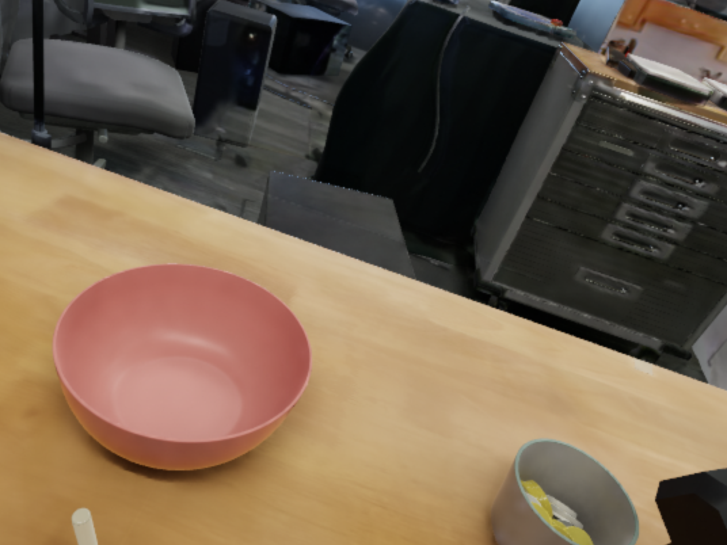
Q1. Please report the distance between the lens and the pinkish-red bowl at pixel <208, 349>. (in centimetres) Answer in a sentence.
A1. Along the camera's viewing axis, the pinkish-red bowl at pixel <208, 349> is 45.6 cm out.

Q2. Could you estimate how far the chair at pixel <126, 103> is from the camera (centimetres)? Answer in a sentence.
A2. In camera coordinates, the chair at pixel <126, 103> has a depth of 135.2 cm.

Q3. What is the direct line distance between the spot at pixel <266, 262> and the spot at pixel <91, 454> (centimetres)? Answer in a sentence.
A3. The spot at pixel <91, 454> lies at a distance from the spot at pixel <266, 262> of about 27.8 cm.

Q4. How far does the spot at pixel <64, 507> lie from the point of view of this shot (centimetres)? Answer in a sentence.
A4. The distance between the lens and the spot at pixel <64, 507> is 32.8 cm.

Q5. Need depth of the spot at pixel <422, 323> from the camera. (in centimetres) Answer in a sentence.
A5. The range from the camera to the spot at pixel <422, 323> is 59.1 cm.

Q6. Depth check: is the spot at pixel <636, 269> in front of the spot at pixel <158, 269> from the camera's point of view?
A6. Nope

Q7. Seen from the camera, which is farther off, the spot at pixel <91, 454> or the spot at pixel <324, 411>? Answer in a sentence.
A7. In this photo, of the spot at pixel <91, 454> and the spot at pixel <324, 411>, the more distant one is the spot at pixel <324, 411>.

